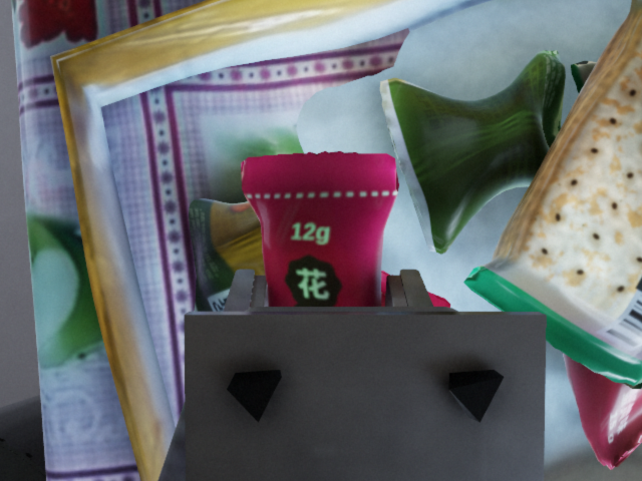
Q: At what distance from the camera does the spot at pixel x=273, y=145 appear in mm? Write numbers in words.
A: Two hundred twenty-nine millimetres
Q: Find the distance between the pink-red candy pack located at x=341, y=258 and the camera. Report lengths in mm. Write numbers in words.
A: One hundred fifty-one millimetres
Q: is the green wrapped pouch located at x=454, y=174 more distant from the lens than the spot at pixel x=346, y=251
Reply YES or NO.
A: YES
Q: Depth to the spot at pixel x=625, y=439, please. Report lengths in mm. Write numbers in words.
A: Two hundred four millimetres
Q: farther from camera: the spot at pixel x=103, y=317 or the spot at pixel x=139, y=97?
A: The spot at pixel x=139, y=97
